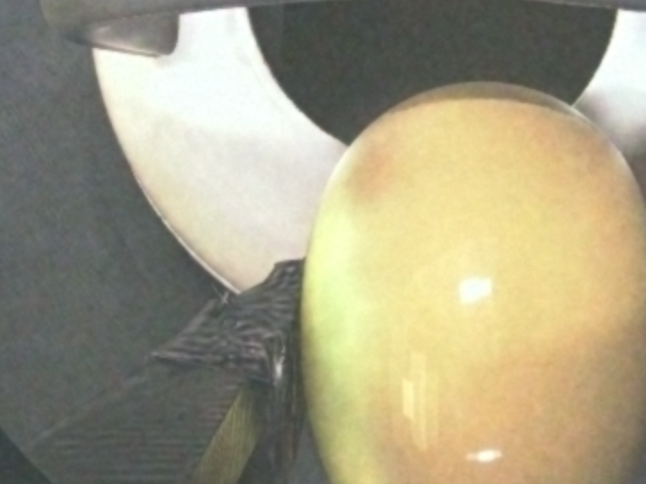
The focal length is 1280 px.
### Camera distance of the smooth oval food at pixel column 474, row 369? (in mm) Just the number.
128

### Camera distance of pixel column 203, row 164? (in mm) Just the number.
192

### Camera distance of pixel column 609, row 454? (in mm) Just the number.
132

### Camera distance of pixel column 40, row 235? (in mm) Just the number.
256

